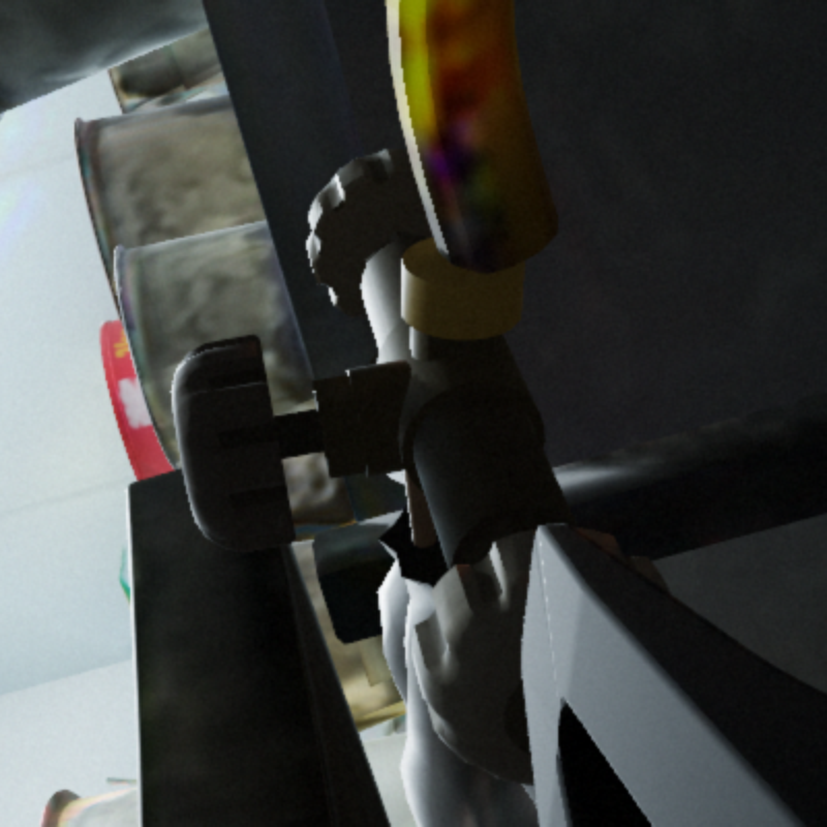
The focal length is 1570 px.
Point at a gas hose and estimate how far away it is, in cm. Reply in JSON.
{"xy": [447, 79], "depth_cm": 18.9}
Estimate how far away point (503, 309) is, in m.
0.201
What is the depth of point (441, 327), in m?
0.202
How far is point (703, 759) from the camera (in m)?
0.081
